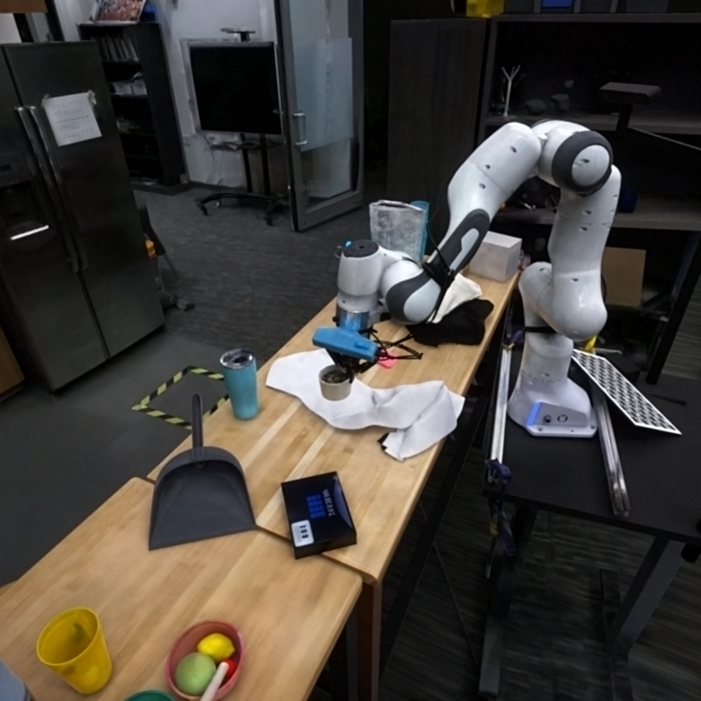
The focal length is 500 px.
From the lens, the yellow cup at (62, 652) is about 0.80 m away.
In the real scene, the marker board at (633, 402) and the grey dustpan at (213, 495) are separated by 1.07 m, point to point.
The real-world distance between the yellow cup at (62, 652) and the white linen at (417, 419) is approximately 0.86 m.
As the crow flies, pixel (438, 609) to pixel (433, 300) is 1.47 m.
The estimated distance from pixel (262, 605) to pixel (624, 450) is 0.91 m.
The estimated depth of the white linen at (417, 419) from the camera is 1.29 m.
